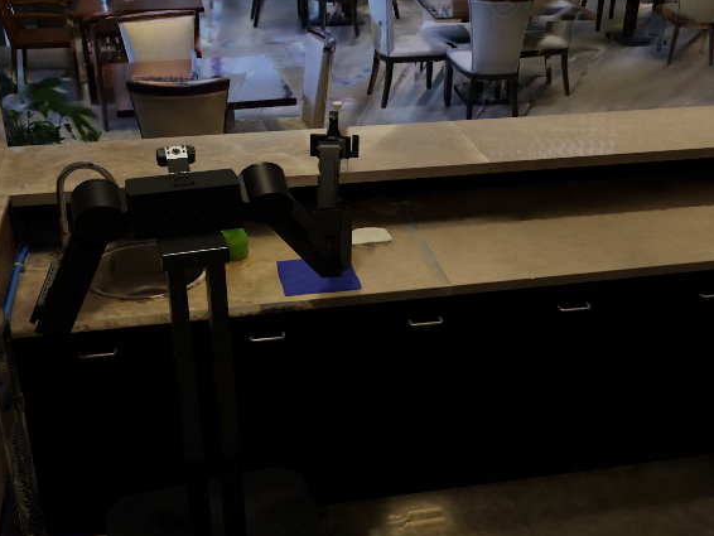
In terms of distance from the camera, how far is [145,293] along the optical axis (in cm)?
306.6

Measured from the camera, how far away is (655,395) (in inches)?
124.78

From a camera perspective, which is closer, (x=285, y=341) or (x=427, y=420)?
(x=285, y=341)

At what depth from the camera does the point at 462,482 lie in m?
3.206

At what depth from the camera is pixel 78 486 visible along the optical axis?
2.880 metres

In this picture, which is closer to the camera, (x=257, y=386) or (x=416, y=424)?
(x=257, y=386)

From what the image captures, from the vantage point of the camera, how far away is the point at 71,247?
2.226m

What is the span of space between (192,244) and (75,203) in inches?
11.24

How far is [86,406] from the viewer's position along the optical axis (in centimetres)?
275.7

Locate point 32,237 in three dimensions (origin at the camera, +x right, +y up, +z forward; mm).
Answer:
(-1060, 99, 3050)

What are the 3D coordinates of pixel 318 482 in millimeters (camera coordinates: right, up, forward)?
(-128, -711, 3057)

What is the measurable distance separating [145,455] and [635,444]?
5.537 ft

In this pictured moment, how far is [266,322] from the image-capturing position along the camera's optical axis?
9.005 ft

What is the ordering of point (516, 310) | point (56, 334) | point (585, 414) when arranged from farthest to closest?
point (585, 414) → point (516, 310) → point (56, 334)

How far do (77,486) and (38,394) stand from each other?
0.360 metres

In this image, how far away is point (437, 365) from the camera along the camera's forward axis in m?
2.934

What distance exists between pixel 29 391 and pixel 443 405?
1.274 m
